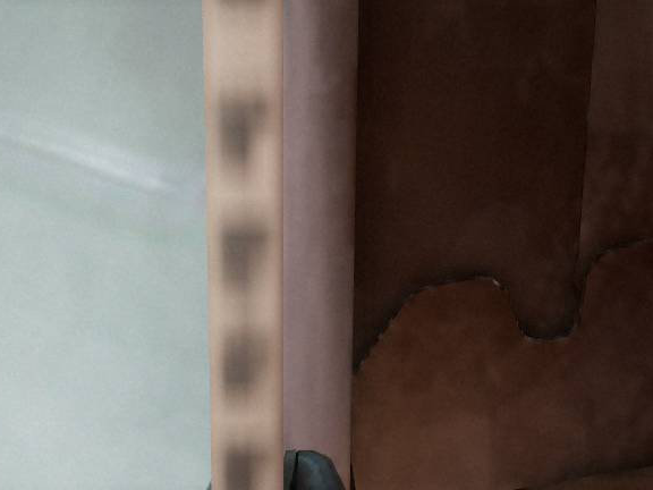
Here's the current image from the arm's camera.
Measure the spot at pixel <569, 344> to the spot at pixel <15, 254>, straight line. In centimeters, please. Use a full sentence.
Measured in 3D, the distance from the spot at pixel <569, 344> to the spot at pixel <15, 254> is 13.3 centimetres.
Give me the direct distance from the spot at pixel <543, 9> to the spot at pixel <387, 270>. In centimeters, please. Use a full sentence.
The spot at pixel <387, 270> lies at a distance from the spot at pixel <543, 9> of about 6.6 centimetres.
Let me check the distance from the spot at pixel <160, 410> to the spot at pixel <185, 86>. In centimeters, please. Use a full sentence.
Taking depth into account, the spot at pixel <160, 410> and the spot at pixel <185, 86> are 8.1 centimetres apart.
